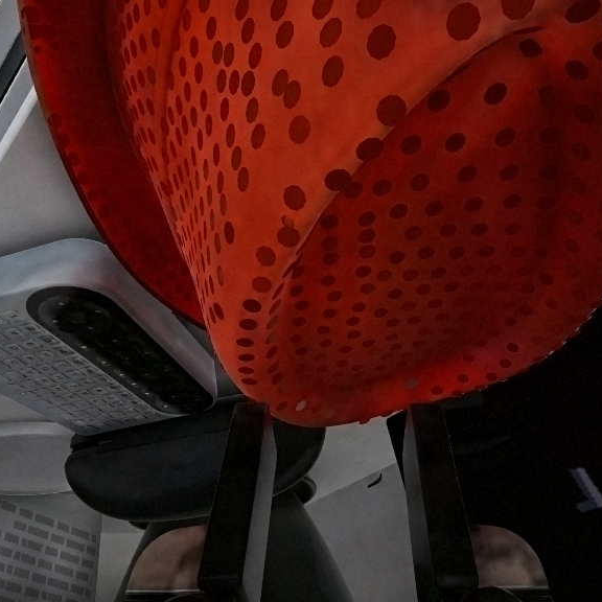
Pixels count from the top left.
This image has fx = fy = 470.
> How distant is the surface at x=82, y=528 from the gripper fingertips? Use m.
roughly 0.418 metres
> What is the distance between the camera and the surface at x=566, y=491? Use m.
roughly 0.246 metres
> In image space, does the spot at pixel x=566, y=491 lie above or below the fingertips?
below
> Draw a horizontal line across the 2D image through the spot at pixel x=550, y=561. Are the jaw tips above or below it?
above
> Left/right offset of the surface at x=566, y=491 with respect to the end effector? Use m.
right by 0.118 metres
